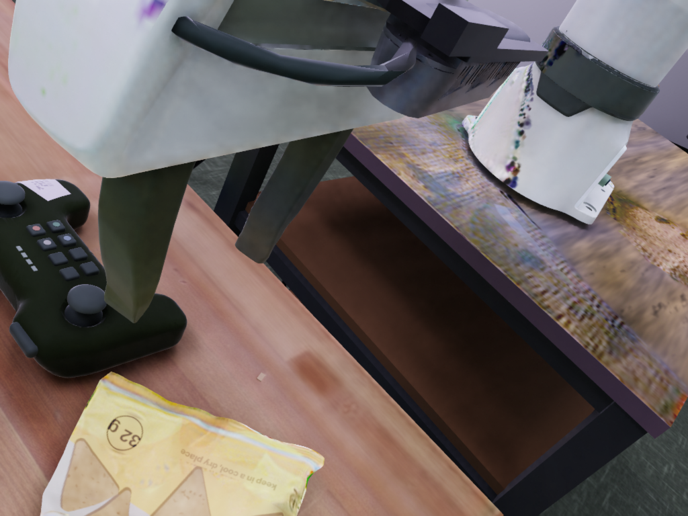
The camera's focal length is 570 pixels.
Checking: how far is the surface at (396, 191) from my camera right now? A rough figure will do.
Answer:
The depth is 52 cm.
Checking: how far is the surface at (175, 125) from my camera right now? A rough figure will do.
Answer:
The depth is 15 cm.
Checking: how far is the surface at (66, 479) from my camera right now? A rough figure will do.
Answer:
The depth is 28 cm.
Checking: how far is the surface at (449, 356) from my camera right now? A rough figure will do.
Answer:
The depth is 65 cm.
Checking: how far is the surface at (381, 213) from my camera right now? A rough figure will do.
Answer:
The depth is 81 cm.
